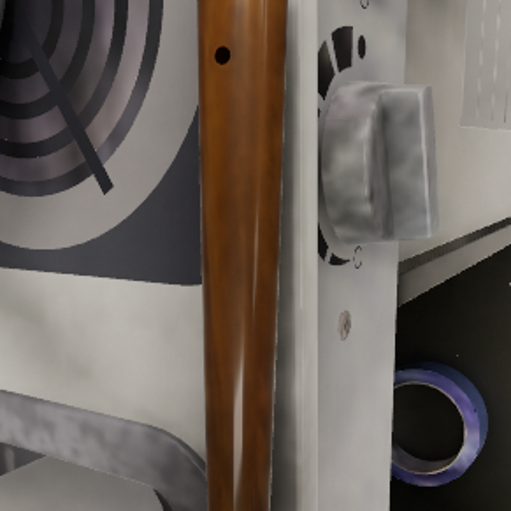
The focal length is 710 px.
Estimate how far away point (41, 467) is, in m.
0.242
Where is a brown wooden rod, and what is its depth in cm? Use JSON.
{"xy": [225, 55], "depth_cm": 12.6}
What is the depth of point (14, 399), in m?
0.200
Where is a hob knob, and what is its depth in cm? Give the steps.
Position in the image: (362, 195)
Edges: (374, 82), (383, 243)
Apparent span = sqrt((383 - 374)**2 + (243 - 82)**2) = 161 px
True span ~ 4.1 cm
Distance = focal length * true span / apparent span = 710 * 4.1 / 161 = 18.1 cm
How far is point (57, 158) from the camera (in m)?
0.174
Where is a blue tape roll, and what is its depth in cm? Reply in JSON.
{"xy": [417, 374], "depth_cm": 57.6}
